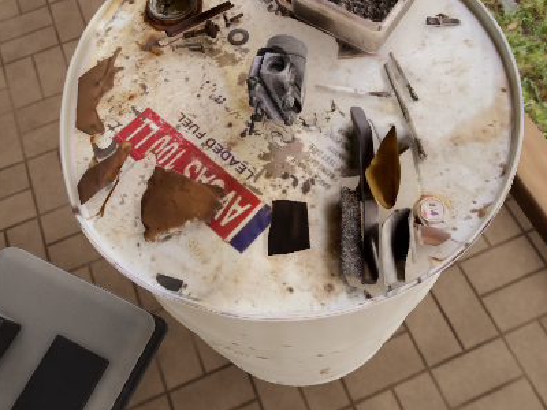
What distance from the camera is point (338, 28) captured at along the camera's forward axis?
657 millimetres

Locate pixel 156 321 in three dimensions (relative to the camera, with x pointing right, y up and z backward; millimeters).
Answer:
(-299, -299, -1295)

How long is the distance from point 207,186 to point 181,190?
0.099 feet

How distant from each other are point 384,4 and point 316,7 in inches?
3.76

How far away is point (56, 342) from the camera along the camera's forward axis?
1.198m

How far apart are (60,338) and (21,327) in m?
0.111

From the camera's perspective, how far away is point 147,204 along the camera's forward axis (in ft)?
1.916

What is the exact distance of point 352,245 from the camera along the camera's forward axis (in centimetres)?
54.1

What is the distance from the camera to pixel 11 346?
3.968 ft

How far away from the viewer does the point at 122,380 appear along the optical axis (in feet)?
3.908

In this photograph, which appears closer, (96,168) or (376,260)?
(376,260)

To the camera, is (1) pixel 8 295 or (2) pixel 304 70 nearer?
(2) pixel 304 70

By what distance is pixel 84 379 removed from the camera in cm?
115.9

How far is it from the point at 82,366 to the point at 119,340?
97 mm

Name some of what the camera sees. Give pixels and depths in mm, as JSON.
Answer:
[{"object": "large brush", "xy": [356, 245], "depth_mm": 544}, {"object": "folded grey sheet", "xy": [398, 242], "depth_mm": 549}, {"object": "plastic tub", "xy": [324, 19], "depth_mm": 661}, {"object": "brown scrap", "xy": [100, 79], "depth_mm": 672}]

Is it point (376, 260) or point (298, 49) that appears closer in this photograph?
point (376, 260)

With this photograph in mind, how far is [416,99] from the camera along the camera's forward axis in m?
0.622

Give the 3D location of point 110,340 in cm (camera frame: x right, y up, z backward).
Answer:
(-38.6, -32.1, -119.7)
